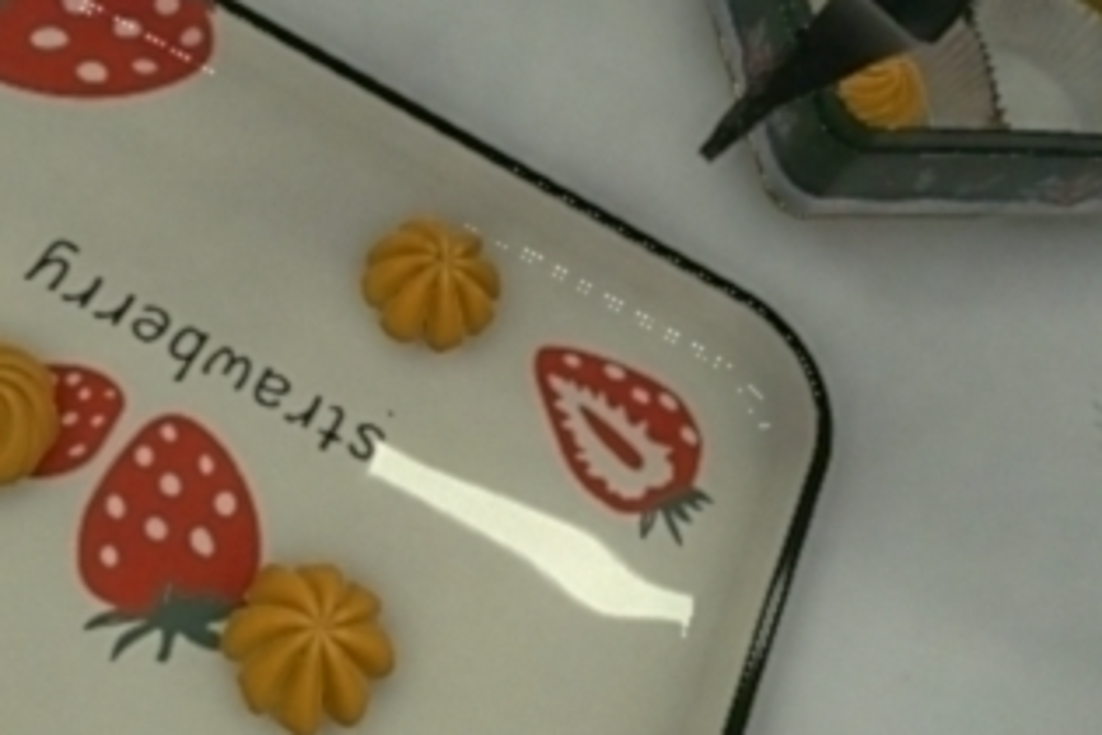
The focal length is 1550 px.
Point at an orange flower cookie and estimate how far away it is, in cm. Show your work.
Pixel: (316, 666)
Opposite edges: (267, 713), (352, 581)
Size in pixels = √((352 - 267)² + (713 - 581)²) = 157 px
Physical size ≈ 4.0 cm
Distance = focal length × physical size / size in pixels = 1550 × 4.0 / 157 = 39.5 cm
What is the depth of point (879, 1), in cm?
31.5
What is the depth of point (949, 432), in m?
0.525
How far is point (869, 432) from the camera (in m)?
0.512
